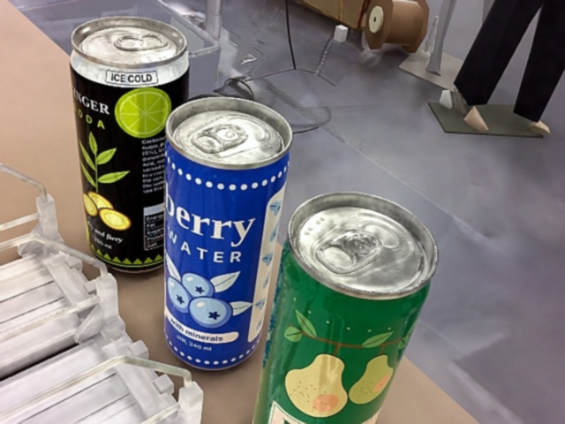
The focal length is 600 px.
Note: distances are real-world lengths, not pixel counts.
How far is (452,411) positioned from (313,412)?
11.9cm

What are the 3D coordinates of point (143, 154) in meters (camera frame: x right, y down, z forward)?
(-0.069, -0.029, 0.295)

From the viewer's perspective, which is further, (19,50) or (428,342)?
(428,342)

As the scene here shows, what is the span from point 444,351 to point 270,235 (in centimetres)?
135.4

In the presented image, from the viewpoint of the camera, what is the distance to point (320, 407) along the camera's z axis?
0.716 feet

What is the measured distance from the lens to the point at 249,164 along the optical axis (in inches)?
8.86

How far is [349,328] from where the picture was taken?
190mm

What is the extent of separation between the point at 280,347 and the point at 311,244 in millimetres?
43

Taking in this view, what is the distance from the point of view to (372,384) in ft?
0.696

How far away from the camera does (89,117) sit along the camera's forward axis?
285 millimetres

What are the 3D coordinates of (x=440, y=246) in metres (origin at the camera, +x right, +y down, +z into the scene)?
(0.483, 0.104, 1.823)

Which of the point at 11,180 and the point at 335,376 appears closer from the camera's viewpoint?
the point at 335,376

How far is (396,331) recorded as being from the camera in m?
0.195

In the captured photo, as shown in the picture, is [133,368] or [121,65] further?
[133,368]

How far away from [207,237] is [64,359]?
0.107 metres

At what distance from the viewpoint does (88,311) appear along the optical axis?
1.034 feet

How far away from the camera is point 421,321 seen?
1.571 m

